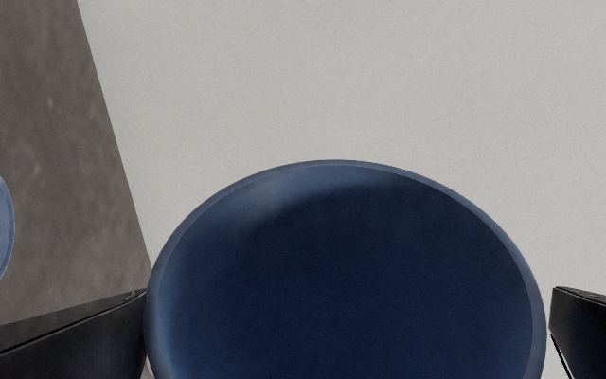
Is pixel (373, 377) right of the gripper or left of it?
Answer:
right
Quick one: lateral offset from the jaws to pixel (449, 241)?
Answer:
2.7 cm to the right
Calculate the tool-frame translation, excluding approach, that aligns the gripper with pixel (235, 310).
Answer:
3.0 cm to the left / 1.2 cm down
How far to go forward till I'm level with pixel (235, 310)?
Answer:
3.3 cm
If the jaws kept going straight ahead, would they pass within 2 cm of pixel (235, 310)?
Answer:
no
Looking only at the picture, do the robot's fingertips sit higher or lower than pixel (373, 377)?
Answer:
higher
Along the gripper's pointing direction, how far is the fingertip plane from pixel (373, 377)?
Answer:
6.1 cm
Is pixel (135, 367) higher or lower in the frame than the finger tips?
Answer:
lower
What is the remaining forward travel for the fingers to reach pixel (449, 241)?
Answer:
2.1 cm
